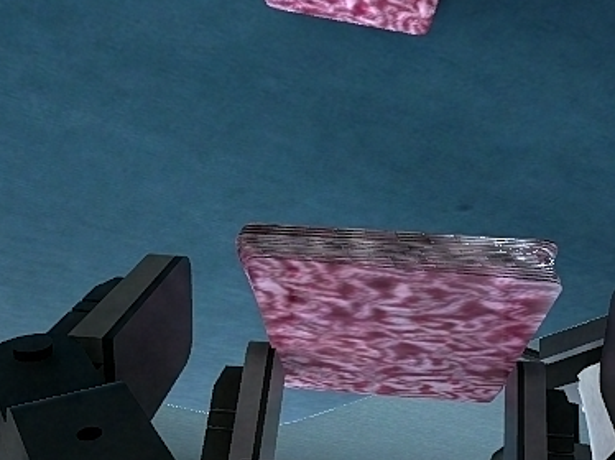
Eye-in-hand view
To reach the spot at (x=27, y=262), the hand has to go left.
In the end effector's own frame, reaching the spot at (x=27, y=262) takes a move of 26.0 cm left, 12.3 cm down and 33.5 cm forward.
